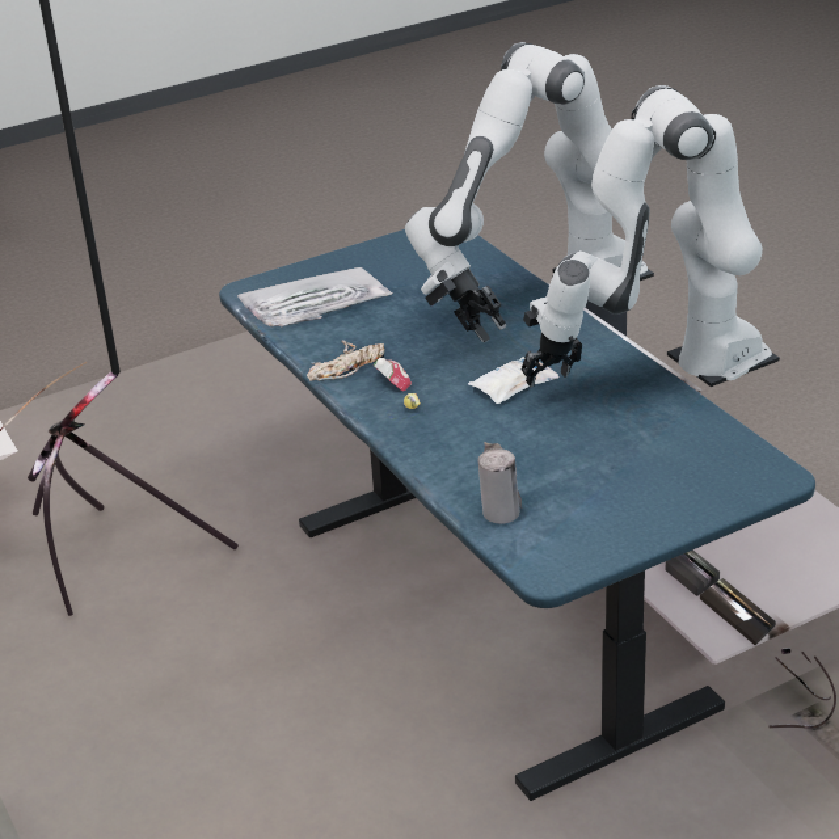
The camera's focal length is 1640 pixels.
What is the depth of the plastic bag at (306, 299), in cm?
431.6
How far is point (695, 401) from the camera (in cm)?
375.9
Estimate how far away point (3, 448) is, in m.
4.608
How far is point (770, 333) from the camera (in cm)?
538.9
